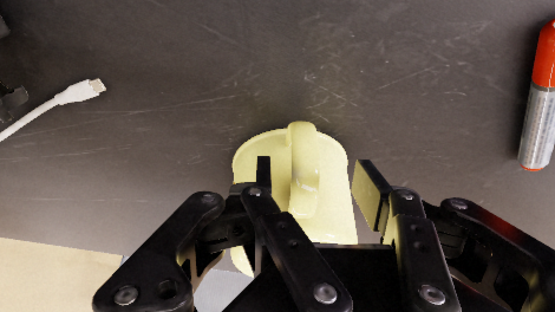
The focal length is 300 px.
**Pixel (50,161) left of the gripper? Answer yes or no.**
yes

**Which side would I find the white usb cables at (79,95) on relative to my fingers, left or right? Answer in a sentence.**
In this image, the white usb cables at (79,95) sit on the gripper's left.

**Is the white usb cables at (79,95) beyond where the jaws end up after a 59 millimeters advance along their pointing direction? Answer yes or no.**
no

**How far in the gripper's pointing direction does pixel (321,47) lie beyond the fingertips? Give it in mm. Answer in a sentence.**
The forward offset of pixel (321,47) from the gripper's fingertips along the tool axis is 28 millimeters.

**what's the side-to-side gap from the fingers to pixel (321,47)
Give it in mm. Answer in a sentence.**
The left/right displacement of pixel (321,47) relative to the tool tip is 6 millimeters to the right.

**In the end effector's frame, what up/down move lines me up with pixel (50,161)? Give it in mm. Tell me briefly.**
Shift 31 millimeters down.

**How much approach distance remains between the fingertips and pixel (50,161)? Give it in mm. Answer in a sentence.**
Moving straight along its axis, the tool tip reaches the level of pixel (50,161) after 79 millimeters.

